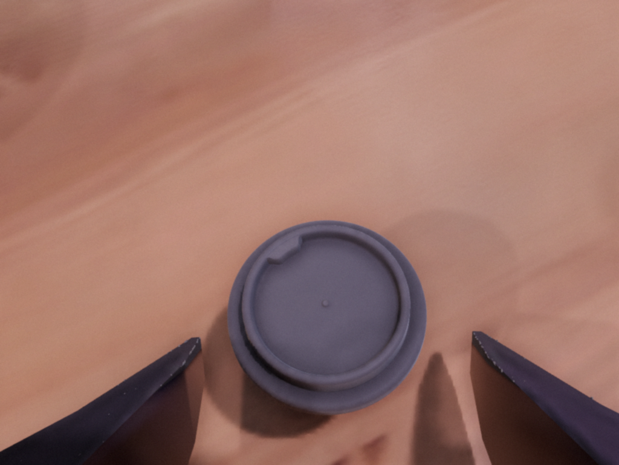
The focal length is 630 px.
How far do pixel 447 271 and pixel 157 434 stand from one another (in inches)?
3.23

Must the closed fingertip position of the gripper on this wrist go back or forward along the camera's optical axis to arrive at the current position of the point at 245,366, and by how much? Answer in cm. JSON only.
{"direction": "back", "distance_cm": 2.5}

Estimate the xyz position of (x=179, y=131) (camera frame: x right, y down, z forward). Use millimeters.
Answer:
(-37, -29, 180)

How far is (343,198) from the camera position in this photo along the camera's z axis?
0.550 ft

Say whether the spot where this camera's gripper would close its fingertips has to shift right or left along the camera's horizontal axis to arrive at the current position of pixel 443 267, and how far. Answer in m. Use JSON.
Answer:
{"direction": "right", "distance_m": 0.028}

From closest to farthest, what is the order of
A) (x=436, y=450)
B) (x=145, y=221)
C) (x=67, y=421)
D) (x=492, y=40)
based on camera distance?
(x=67, y=421) → (x=436, y=450) → (x=145, y=221) → (x=492, y=40)

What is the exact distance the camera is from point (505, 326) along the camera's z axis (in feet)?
0.492

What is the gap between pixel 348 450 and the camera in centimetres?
13.9

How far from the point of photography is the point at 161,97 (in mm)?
186

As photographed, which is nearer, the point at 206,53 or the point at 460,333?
the point at 460,333

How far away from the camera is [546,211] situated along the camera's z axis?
0.163 meters

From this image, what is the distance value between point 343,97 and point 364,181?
29 mm

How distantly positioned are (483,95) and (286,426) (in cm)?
10.6

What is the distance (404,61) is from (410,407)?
3.97 inches

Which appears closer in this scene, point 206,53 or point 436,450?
point 436,450

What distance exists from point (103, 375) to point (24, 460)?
6.6 centimetres

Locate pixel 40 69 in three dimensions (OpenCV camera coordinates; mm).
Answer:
(-83, -50, 193)

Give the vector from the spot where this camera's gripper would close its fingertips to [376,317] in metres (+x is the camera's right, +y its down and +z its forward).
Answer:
(0.006, -0.012, -0.026)

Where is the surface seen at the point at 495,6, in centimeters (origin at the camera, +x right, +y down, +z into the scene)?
(5.8, -7.0, 19.5)

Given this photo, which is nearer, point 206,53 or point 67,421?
point 67,421

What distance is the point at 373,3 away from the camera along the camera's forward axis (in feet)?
0.649

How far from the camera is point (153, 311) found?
15.6 centimetres

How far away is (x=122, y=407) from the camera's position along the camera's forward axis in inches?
3.95

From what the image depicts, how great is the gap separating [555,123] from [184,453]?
0.129m

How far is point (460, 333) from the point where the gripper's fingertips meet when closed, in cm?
3.4

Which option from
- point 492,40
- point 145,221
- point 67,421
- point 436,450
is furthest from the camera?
point 492,40

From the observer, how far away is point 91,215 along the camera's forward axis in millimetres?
169
